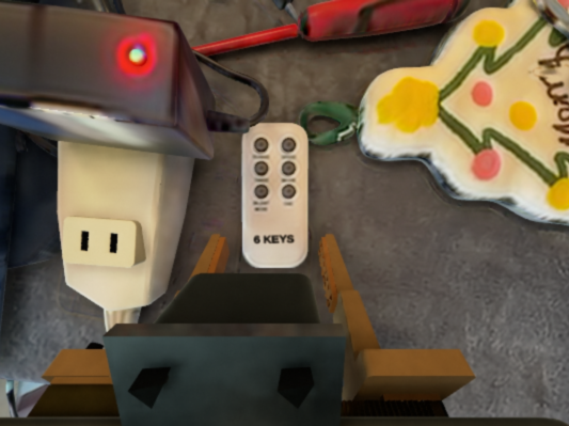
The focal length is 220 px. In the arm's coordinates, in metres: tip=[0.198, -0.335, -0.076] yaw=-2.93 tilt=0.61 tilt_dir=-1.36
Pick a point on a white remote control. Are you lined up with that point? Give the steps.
White remote control: at (280, 218)
Spot straight below the gripper: (274, 241)
Offset right in the image ≈ 0.004 m
Offset up in the image ≈ 0.013 m
Image right, in the arm's axes = (cos(yaw), sin(yaw)) = (cos(-2.93), sin(-2.93)) = (-0.978, -0.210)
Image up, in the arm's axes = (-sin(yaw), cos(yaw)) = (0.210, -0.978)
Move = offset right · image right + offset up · image up = 0.004 · (-0.978, -0.210) + 0.013 · (0.210, -0.978) = (-0.001, -0.014) m
Goal = tip + move = (0.198, -0.335) + (-0.001, -0.014) = (0.197, -0.349) m
Length of the move = √((-0.001)² + (-0.014)²) = 0.014 m
Lined up (within 0.02 m)? 0.014 < 0.02, so yes
